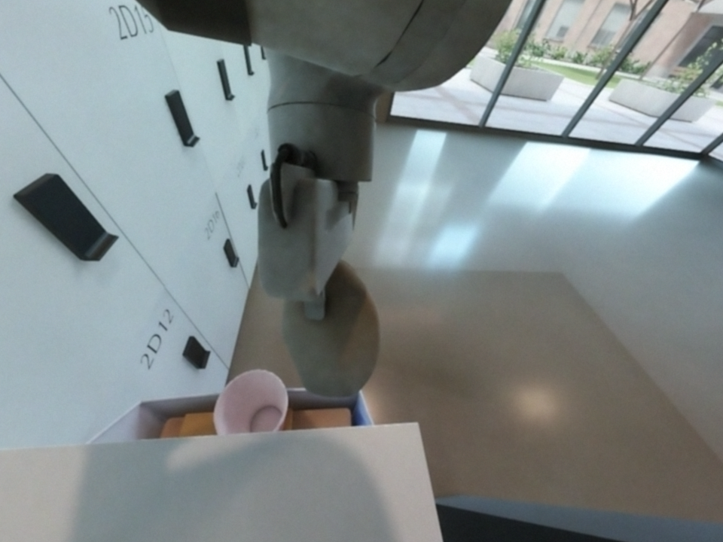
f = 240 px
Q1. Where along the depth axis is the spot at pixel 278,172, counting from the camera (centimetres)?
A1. Roughly 11.8 centimetres from the viewpoint.

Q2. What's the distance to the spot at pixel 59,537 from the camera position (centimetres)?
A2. That's 13.5 centimetres.

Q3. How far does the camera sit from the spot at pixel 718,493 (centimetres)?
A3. Estimated at 88.7 centimetres.

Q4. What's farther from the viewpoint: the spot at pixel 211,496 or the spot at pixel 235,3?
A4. The spot at pixel 211,496 is the farther one.

